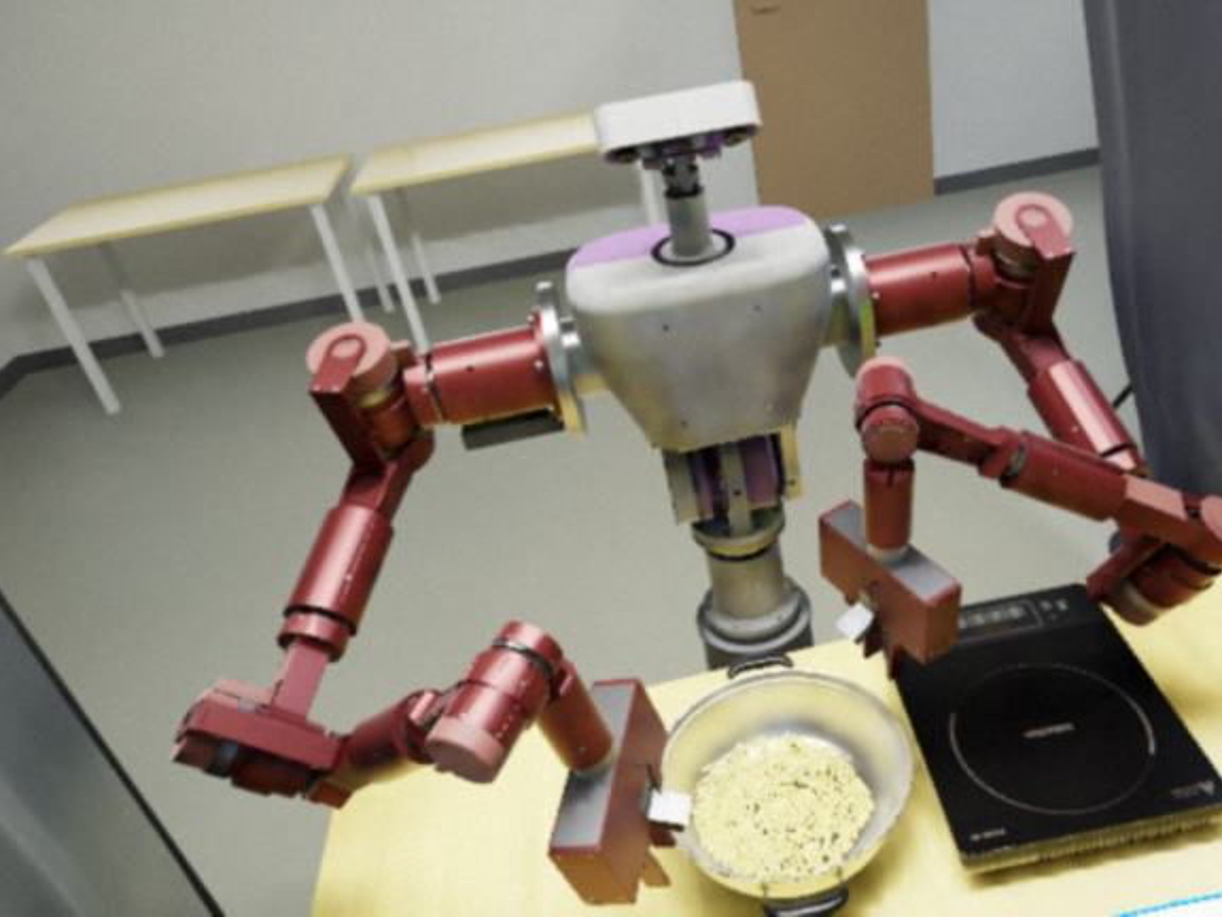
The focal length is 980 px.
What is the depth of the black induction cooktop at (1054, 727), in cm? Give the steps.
Physical size: about 28.3 cm
Opposite edges: (927, 775), (1160, 688)
Apparent size = sqrt((1160 - 927)^2 + (775 - 688)^2) = 249 px
Distance = focal length * physical size / apparent size = 980 * 28.3 / 249 = 111.4 cm
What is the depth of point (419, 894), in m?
1.045
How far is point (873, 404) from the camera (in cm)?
87.3
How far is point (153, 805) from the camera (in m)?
2.193
